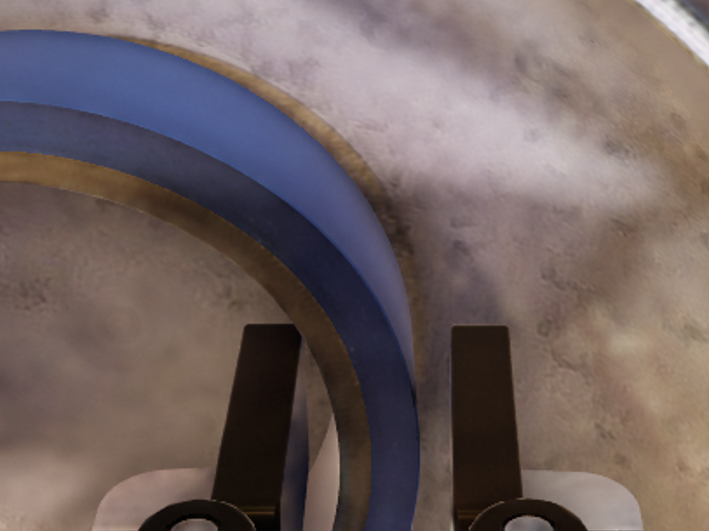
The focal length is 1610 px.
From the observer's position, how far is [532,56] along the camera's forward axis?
17.8cm

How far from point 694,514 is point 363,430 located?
0.141 ft

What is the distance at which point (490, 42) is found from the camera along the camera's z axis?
0.592ft

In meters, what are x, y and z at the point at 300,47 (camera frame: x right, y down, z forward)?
(-0.007, -0.026, 0.195)

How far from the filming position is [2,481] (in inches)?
9.13

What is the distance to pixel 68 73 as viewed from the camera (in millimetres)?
183

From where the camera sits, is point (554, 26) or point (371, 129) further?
point (371, 129)

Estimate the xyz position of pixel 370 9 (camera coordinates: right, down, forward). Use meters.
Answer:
(0.002, -0.030, 0.186)

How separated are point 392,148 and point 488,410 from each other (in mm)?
42

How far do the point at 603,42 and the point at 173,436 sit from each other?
0.305 ft

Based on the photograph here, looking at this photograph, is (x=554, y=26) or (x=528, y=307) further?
(x=528, y=307)

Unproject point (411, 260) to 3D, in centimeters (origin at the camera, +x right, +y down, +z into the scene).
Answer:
(0.8, -0.1, 21.2)

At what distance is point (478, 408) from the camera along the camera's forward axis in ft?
0.576

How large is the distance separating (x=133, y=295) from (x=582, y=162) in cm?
6.5

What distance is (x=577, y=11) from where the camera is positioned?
16.3 centimetres

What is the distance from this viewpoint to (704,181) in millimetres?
170

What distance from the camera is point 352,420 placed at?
0.634 feet

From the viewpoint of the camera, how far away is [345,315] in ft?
0.613

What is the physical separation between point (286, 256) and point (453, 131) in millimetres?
28

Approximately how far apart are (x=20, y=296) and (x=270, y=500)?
0.069 metres

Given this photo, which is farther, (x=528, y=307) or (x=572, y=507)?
(x=528, y=307)
